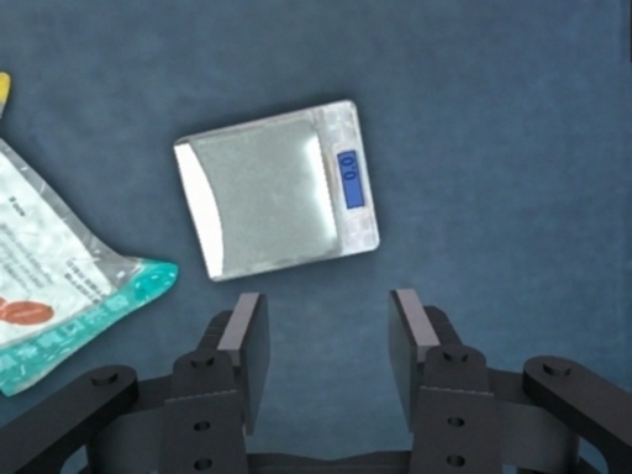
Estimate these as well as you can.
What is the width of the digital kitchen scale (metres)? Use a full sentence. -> The estimated width of the digital kitchen scale is 0.125 m.
